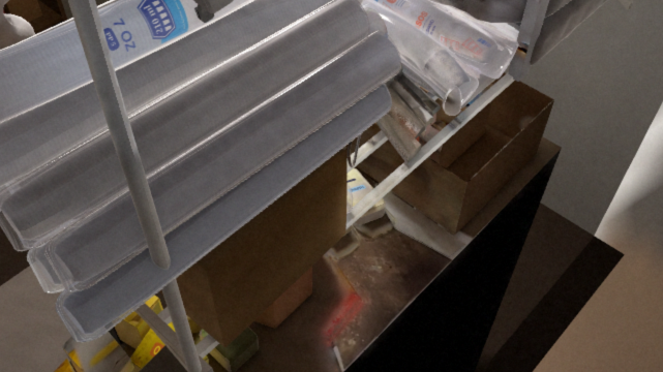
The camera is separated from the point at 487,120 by 2.22 meters.
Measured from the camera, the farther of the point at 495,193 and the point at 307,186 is the point at 495,193.
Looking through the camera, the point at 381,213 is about 2.02 meters away.
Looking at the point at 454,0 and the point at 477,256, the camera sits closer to the point at 454,0.
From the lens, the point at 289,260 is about 1.17 meters away.
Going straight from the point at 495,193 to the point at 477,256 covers 0.21 meters.
